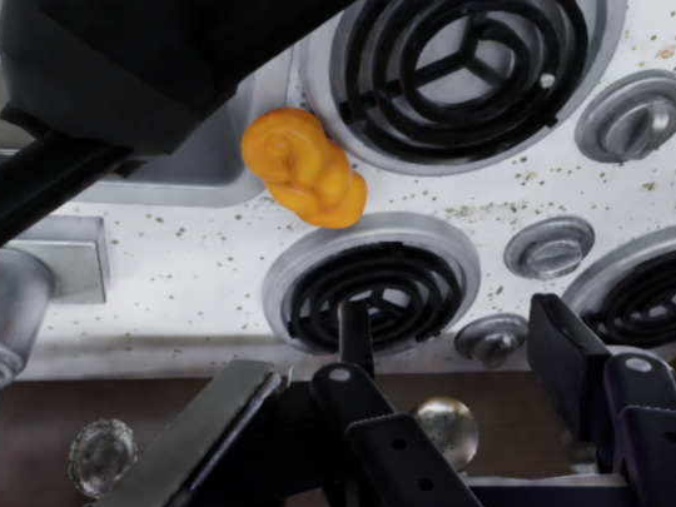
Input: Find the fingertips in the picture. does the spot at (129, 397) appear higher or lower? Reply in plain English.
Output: The spot at (129, 397) is lower in the picture.
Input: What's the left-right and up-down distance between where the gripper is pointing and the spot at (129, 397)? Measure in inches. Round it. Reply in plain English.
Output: Go 7 inches left and 6 inches down.
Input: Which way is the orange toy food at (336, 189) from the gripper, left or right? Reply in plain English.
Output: Hmm, left.
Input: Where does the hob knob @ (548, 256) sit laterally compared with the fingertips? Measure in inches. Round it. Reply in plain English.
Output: 4 inches right, roughly.
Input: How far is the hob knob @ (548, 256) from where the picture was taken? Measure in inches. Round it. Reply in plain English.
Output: Its depth is about 14 inches.
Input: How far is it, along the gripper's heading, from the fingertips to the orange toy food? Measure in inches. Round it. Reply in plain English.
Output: 4 inches ahead.
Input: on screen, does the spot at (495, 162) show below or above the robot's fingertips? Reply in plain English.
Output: The spot at (495, 162) appears above the robot's fingertips in the 2D image.
